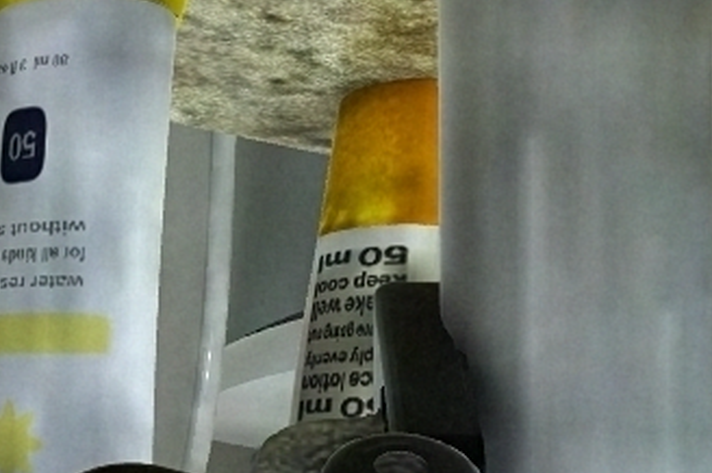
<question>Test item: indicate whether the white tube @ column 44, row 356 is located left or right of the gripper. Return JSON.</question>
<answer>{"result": "left"}</answer>
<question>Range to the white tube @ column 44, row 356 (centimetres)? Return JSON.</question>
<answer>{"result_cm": 26.4}</answer>
